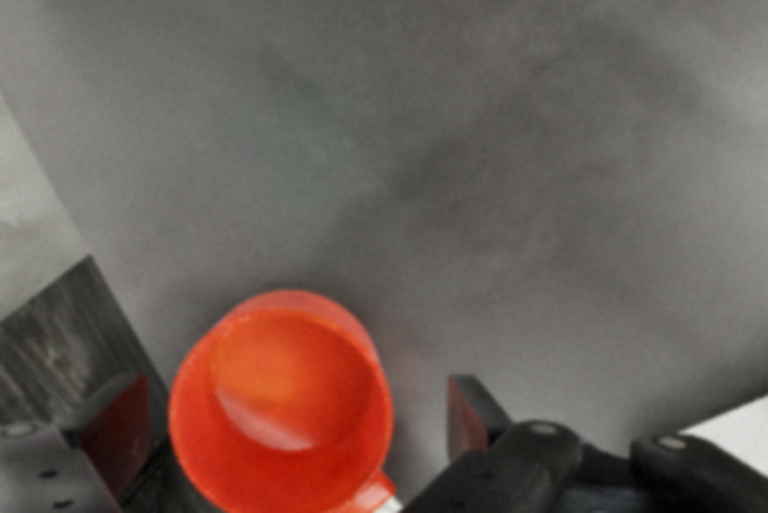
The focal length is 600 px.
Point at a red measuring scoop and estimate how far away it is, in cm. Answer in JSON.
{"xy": [241, 401], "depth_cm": 17.4}
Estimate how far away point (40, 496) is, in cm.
7.1
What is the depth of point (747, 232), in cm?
15.9
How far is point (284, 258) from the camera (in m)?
0.187
